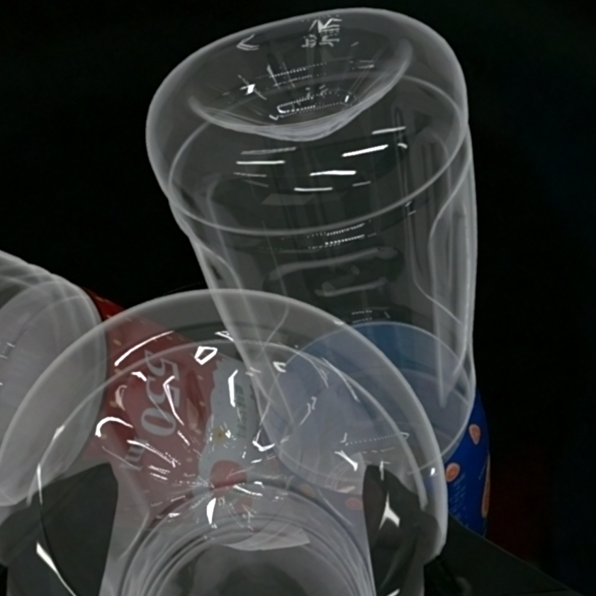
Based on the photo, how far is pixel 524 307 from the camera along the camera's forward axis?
236 mm

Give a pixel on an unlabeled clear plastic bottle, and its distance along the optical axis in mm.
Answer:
(256, 429), 107 mm

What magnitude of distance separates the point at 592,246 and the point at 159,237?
7.07 inches

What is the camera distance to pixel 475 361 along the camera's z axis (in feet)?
0.948

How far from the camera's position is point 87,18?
0.181 metres

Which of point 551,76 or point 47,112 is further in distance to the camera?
point 47,112

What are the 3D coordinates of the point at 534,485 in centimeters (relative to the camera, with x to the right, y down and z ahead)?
(7.6, 6.1, 25.1)

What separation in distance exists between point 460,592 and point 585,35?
111mm

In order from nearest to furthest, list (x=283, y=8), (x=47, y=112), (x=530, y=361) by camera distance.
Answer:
(x=283, y=8), (x=47, y=112), (x=530, y=361)

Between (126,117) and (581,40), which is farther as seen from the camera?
(126,117)

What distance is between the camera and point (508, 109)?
183mm

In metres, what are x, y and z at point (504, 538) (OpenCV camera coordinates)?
(0.071, 0.083, 0.267)

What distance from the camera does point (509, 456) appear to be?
0.897ft

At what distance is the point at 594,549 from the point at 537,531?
37 mm

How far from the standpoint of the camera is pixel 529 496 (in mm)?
254

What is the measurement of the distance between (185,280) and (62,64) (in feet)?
0.626

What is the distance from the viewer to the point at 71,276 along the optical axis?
304 mm

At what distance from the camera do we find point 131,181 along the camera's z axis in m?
0.263
